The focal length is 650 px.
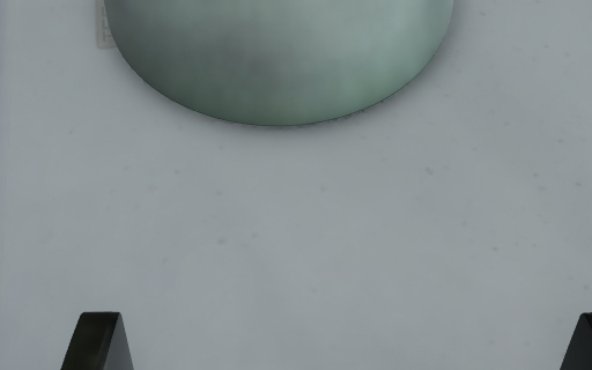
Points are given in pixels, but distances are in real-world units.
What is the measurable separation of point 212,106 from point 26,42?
89 mm

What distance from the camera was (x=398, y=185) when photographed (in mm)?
237

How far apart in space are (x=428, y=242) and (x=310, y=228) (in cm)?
4.1

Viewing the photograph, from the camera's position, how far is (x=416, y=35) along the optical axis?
24.1 centimetres

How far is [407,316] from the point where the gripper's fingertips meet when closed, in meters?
0.08

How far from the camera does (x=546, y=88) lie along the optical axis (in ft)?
0.85

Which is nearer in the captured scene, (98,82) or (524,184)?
(524,184)

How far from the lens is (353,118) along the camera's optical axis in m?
0.25

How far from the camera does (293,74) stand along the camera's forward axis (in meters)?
0.23

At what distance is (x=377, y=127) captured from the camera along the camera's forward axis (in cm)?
24.9

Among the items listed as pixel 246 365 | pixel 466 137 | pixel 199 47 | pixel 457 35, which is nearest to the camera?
pixel 246 365

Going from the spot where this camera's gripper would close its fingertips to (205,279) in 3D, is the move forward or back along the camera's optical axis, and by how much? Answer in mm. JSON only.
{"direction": "forward", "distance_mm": 81}

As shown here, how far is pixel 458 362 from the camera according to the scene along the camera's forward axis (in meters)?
0.20

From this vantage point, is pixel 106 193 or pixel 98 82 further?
pixel 98 82

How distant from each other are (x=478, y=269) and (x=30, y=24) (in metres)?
0.20

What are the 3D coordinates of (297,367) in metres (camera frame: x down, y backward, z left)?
(0.057, -0.204, -0.001)

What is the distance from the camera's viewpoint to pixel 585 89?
0.847 ft

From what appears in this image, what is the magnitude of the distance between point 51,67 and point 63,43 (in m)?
0.01

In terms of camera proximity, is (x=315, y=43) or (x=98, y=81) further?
(x=98, y=81)

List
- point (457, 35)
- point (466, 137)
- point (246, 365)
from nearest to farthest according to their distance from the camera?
point (246, 365) < point (466, 137) < point (457, 35)

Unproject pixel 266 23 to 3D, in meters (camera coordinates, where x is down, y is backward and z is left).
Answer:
(-0.053, -0.215, 0.010)

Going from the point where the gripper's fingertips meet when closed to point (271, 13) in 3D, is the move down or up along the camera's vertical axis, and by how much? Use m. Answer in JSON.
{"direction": "up", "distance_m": 0.080}

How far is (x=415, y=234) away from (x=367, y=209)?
0.02 metres

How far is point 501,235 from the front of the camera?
8.93 inches

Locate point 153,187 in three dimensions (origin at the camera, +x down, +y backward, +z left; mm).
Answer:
(1, -236, 51)

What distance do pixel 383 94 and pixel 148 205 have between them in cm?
9.7

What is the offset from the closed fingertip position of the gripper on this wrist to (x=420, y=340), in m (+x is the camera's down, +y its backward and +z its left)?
(0.026, -0.071, -0.029)
